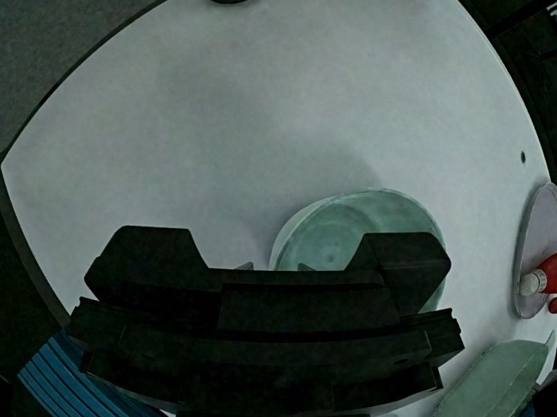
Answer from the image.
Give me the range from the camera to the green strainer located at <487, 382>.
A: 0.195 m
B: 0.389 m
A
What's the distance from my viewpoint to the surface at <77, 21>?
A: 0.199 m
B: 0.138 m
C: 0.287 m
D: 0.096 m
B
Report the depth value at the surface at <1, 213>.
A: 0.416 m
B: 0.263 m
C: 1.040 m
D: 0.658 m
D
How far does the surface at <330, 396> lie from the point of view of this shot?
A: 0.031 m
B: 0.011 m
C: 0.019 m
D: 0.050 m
A
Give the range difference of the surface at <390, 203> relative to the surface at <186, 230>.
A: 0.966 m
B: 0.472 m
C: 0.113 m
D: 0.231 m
C
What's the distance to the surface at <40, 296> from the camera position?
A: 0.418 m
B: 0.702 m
B
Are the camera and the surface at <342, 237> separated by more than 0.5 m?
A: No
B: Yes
A
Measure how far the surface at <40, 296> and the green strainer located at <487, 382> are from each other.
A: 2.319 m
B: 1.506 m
B
